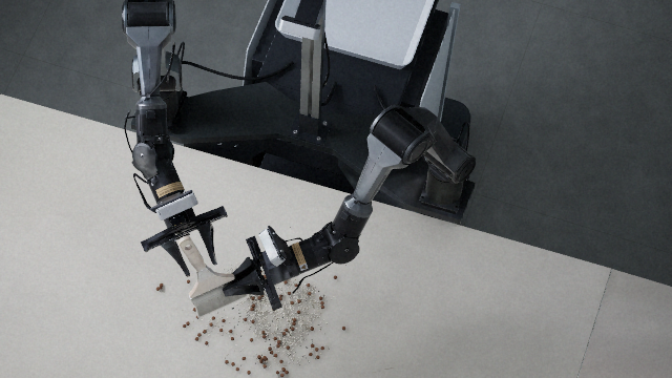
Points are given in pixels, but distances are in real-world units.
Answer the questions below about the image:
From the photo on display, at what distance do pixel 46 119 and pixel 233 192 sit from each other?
0.42m

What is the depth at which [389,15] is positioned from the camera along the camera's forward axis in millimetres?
4231

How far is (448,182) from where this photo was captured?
3.87m

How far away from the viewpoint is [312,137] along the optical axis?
4.04 m

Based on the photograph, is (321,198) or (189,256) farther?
(321,198)

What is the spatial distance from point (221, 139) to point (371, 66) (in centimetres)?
36.5

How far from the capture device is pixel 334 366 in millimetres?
3820

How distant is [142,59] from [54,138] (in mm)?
494

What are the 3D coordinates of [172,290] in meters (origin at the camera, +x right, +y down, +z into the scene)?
(-0.320, 0.198, 3.892)

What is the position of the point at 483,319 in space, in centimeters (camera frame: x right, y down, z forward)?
(28.8, 25.5, 387.7)

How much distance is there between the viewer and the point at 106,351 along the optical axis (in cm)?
382.5

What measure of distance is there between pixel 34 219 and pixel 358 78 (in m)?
0.74

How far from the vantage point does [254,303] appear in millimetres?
3882

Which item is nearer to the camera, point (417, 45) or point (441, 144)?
point (441, 144)

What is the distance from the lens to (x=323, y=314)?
12.711ft

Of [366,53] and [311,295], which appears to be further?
[366,53]

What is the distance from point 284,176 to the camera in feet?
13.20
